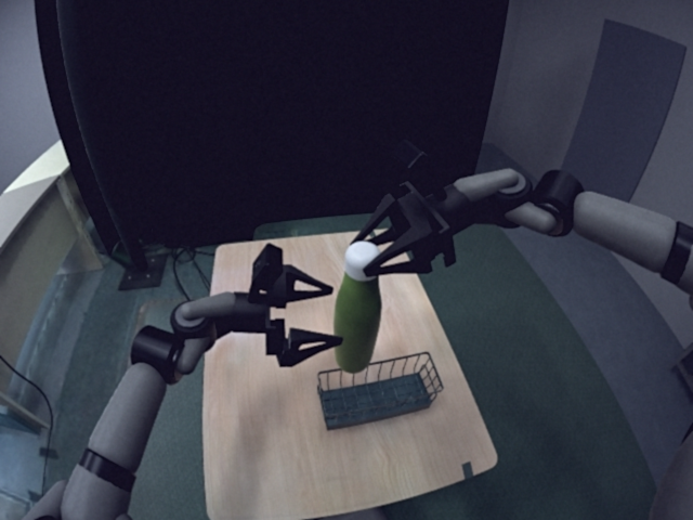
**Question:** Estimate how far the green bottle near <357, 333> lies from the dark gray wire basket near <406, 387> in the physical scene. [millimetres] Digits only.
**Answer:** 297

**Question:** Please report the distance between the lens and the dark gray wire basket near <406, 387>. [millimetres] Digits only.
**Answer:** 632

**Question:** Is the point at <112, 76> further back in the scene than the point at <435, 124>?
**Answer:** no

